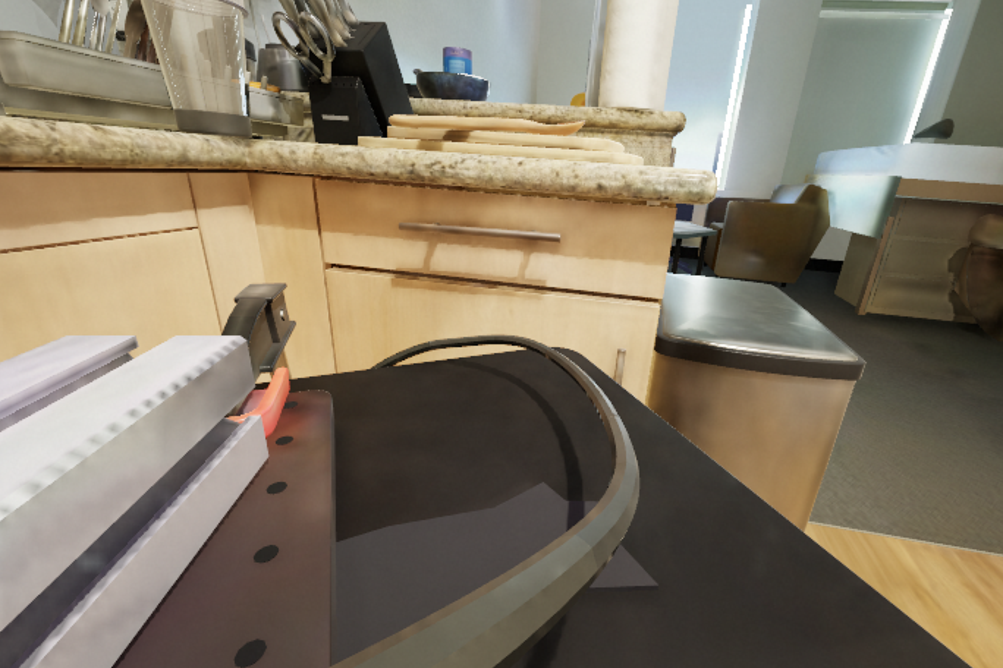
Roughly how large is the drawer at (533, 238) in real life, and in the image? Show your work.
Physical size ≈ 46.2 cm
Endpoints: (319, 215), (669, 253)
Size in the image = √((669 - 319)² + (253 - 215)²) = 352 px
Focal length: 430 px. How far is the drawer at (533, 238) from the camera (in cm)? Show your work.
Distance = focal length · physical size / size in the image = 430 · 46.2 / 352 = 56.4 cm
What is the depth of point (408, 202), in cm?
55.4
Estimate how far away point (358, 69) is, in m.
0.75
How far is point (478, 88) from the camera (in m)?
1.01
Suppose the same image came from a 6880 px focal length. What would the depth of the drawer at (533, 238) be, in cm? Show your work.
Distance = focal length · physical size / size in the image = 6880 · 46.2 / 352 = 903.0 cm
